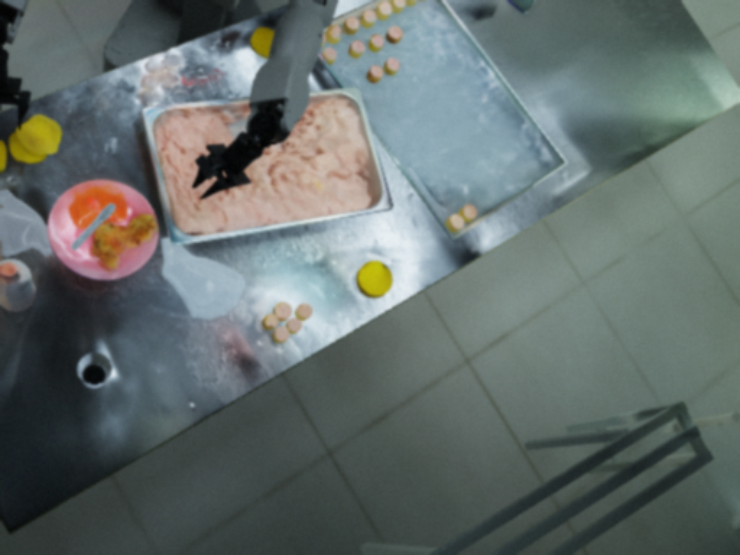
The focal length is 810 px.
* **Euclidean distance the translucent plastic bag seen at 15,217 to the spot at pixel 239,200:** 47 centimetres
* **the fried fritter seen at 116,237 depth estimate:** 174 centimetres
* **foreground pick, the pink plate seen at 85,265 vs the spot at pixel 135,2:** The pink plate seen at 85,265
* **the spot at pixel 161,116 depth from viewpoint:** 182 centimetres
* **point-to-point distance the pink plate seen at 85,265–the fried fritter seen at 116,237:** 8 centimetres
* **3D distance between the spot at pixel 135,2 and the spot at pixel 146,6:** 4 centimetres
